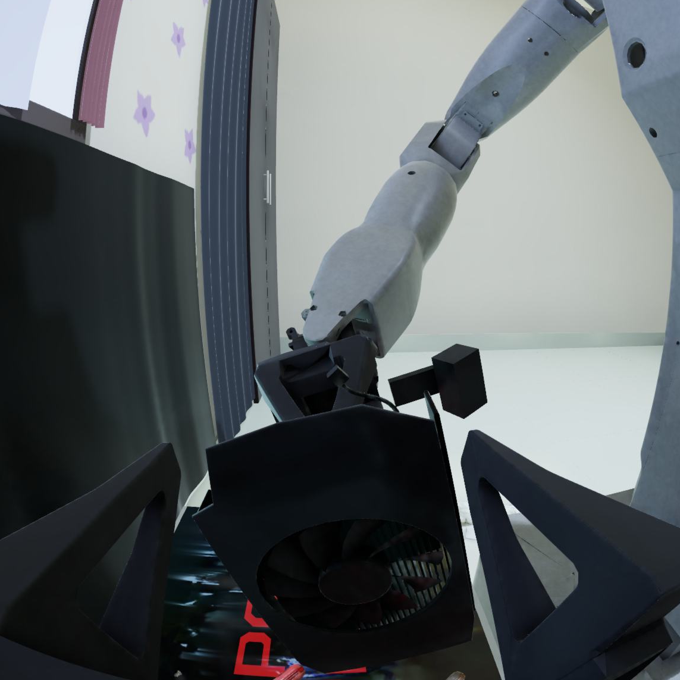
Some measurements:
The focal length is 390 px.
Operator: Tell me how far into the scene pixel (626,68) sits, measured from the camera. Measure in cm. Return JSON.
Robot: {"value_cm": 21.3}
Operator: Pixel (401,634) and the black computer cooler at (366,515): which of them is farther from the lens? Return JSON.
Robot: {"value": "pixel (401,634)"}
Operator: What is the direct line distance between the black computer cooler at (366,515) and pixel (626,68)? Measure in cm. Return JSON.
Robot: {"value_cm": 38.3}
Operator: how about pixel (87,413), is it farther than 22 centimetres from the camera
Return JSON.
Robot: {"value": true}
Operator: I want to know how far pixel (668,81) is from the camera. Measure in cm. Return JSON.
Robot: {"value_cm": 17.4}
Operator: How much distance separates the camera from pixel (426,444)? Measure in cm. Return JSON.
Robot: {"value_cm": 12.3}
